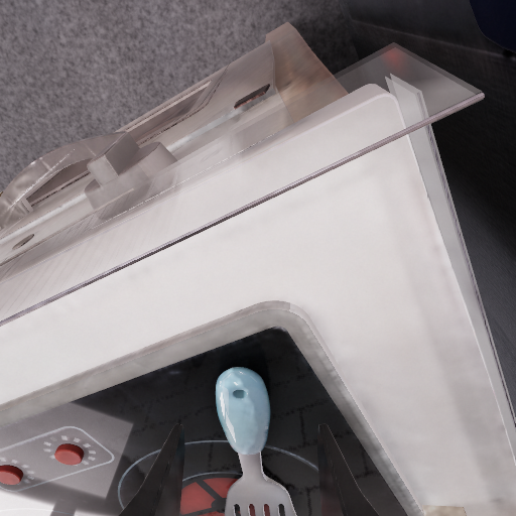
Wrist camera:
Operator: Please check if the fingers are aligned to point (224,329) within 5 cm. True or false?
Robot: True.
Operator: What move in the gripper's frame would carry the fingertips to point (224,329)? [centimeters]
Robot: Measured from the fingertips in the gripper frame, point (224,329) lies 0.9 cm to the left, 3.8 cm up and 0.7 cm forward.
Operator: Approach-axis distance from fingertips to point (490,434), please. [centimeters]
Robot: 2.6 cm from the fingertips.
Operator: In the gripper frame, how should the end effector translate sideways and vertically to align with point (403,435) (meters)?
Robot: You'd move 0.065 m to the right and 0.023 m down.
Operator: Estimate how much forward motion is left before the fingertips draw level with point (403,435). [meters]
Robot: I'd say 0.027 m.
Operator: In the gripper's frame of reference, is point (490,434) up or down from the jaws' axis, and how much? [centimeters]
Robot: The TCP, moving up or down in the gripper's frame to center on point (490,434), needs to go 2.1 cm down.
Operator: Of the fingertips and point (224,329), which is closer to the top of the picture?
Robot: Point (224,329) is nearer the top of the picture than the fingertips.
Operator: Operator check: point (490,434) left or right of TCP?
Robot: Right for point (490,434).
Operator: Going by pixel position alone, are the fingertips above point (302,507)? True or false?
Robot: True.
